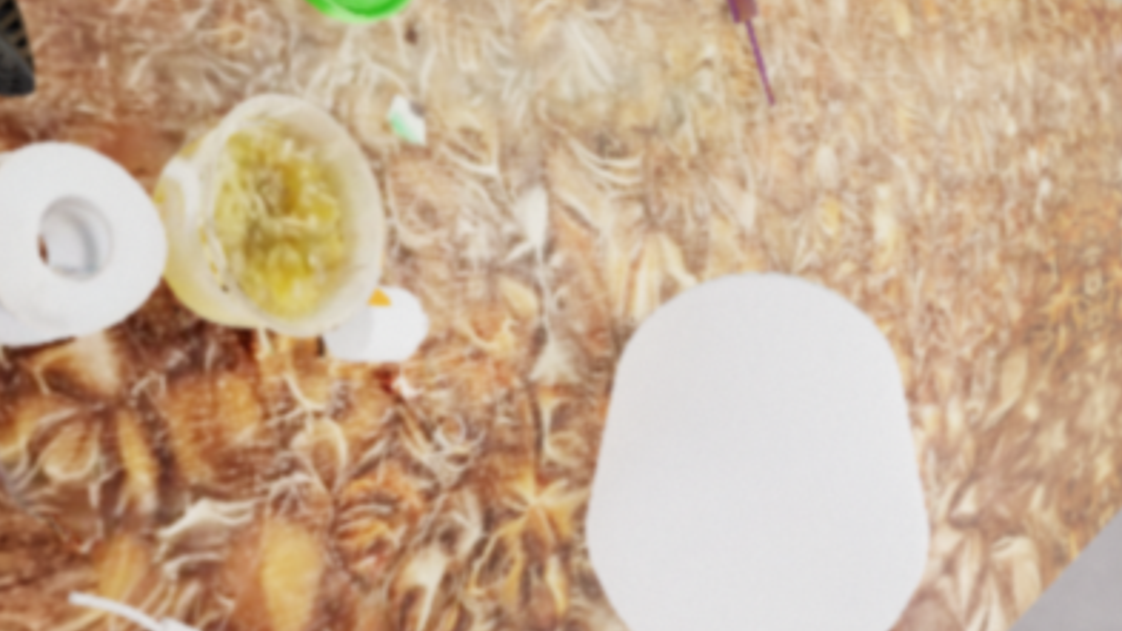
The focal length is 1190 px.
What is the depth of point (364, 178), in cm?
38.4
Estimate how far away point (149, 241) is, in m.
0.322
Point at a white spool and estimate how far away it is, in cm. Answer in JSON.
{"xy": [75, 298], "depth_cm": 30.7}
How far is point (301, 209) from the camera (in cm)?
38.1
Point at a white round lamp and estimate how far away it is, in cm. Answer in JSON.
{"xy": [760, 446], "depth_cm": 40.6}
